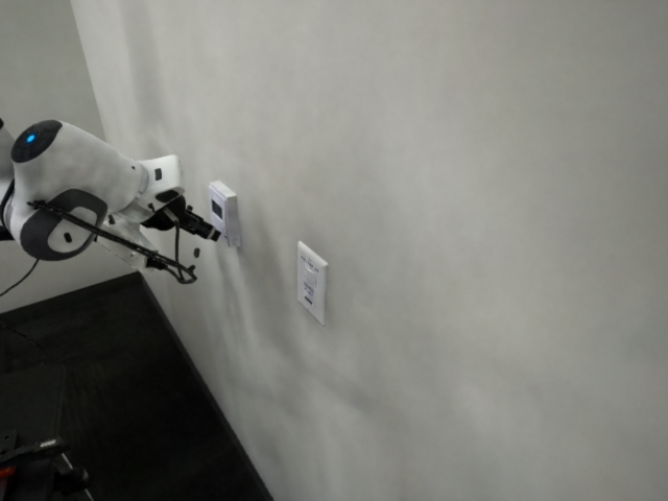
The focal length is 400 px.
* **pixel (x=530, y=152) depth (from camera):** 1 ft
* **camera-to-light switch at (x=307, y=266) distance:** 2 ft
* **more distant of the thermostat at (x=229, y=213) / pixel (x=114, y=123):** Pixel (x=114, y=123)
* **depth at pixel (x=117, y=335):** 6 ft
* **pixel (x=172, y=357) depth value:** 6 ft
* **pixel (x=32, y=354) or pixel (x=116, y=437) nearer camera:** Pixel (x=116, y=437)
